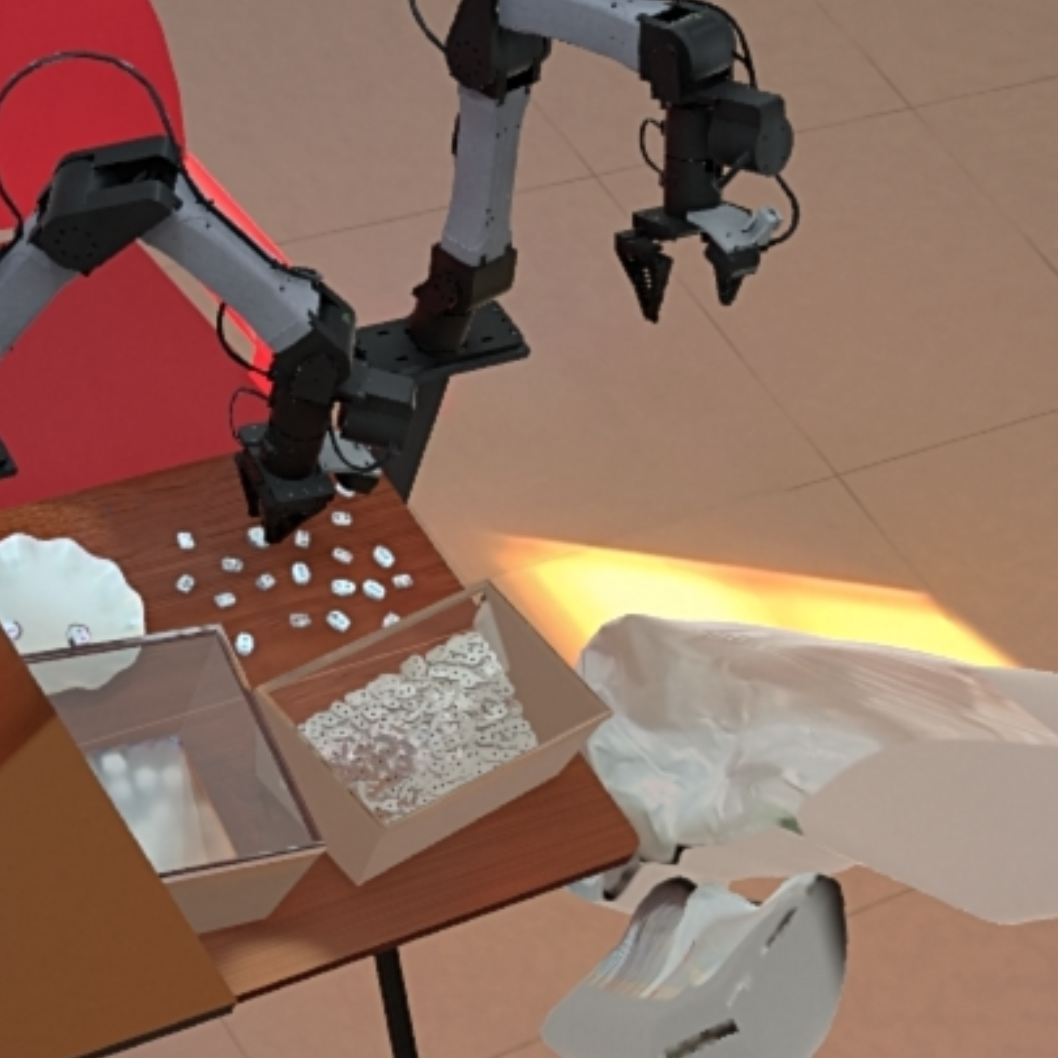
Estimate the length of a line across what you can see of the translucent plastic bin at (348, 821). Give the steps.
Real size ≈ 20.0 cm
Edges: (394, 622), (484, 814)
Size in pixels = √((484 − 394)² + (814 − 622)²) = 212 px
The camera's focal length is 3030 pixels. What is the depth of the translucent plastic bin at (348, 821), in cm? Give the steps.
Distance from the camera = focal length × real size / size in pixels = 3030 × 20.0 / 212 = 285.8 cm
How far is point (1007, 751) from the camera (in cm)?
336.6
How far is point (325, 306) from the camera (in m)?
2.80
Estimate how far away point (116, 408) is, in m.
3.26
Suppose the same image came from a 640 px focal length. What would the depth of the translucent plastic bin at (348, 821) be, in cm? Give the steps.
Distance from the camera = focal length × real size / size in pixels = 640 × 20.0 / 212 = 60.4 cm
